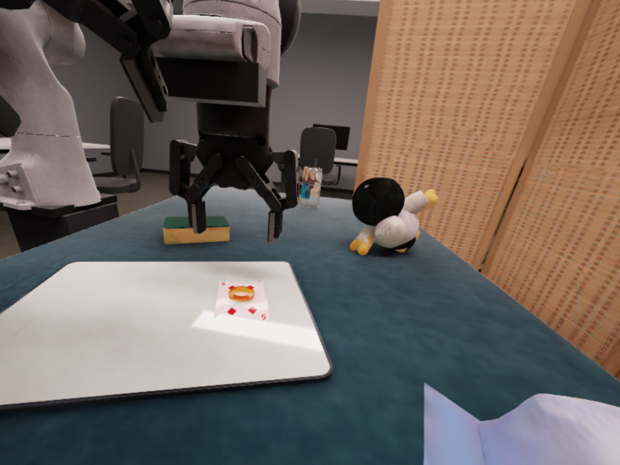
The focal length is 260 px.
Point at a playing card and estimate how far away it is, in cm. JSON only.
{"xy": [257, 310], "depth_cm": 28.8}
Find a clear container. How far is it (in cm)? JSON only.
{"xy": [309, 173], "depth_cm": 75.5}
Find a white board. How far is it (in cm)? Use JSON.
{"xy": [83, 331], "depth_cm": 23.9}
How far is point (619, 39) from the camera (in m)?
0.59
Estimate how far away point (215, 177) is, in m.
0.29
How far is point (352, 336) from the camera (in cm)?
27.2
